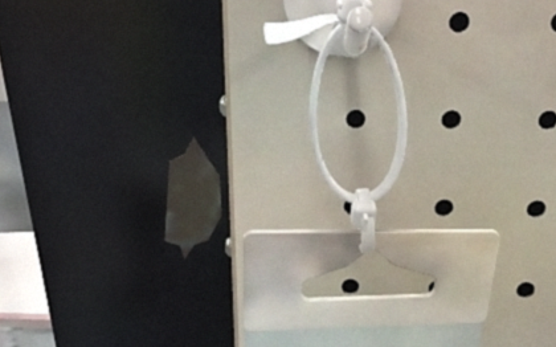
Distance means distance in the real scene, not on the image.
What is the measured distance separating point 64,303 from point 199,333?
0.234 ft

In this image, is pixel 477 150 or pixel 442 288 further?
pixel 477 150

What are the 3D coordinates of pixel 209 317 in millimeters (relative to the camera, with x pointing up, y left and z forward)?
(-74, 35, 373)

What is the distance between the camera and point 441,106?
0.22 metres

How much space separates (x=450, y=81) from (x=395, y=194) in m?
0.04

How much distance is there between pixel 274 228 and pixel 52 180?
0.489ft

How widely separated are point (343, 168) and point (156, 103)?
12.3 cm

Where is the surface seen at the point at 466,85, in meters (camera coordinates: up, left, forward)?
(0.026, -0.056, 0.219)

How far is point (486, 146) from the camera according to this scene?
0.737 feet

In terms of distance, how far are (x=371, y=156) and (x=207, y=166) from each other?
0.12 meters

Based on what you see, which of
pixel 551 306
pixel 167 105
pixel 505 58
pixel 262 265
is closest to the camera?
pixel 262 265

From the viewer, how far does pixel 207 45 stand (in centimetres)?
31.1

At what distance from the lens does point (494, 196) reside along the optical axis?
0.755ft

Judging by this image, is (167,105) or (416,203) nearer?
(416,203)

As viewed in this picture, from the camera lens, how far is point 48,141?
13.15 inches

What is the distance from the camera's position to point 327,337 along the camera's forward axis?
0.15 m

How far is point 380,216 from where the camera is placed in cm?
23.4

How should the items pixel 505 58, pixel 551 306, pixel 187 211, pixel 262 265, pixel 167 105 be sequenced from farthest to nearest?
pixel 187 211 > pixel 167 105 > pixel 551 306 > pixel 505 58 > pixel 262 265

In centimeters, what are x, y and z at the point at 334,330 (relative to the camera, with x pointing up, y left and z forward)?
(-3.2, -1.1, 14.6)

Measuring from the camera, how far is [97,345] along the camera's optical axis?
38.4 centimetres

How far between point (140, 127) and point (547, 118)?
17.9 cm

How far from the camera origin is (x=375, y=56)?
21.8cm
